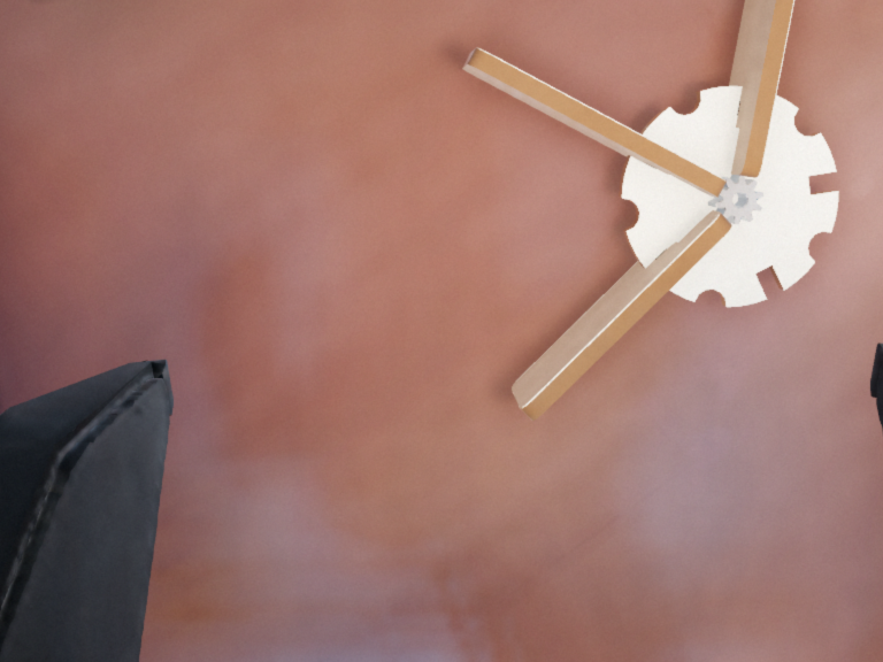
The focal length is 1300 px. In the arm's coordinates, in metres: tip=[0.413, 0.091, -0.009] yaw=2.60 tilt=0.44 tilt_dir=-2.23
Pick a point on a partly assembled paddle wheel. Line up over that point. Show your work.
Partly assembled paddle wheel: pixel (722, 207)
Spot straight below the gripper: (486, 300)
Error right in the picture ≈ 0.029 m
Error up in the picture ≈ 0.012 m
Picture right, in the arm's axes = (cos(yaw), sin(yaw)) = (cos(2.60), sin(2.60)) = (-0.857, 0.516)
Picture up, in the arm's axes = (-sin(yaw), cos(yaw)) = (-0.516, -0.857)
Move = error right × picture right + error up × picture up = 0.029 × (-0.857, 0.516) + 0.012 × (-0.516, -0.857) = (-0.031, 0.005) m
New position = tip + move = (0.413, 0.091) + (-0.031, 0.005) = (0.382, 0.096) m
Distance to move = √((-0.031)² + 0.005²) = 0.031 m
Already lined up (within 0.02 m)? 0.031 ≥ 0.02, so no
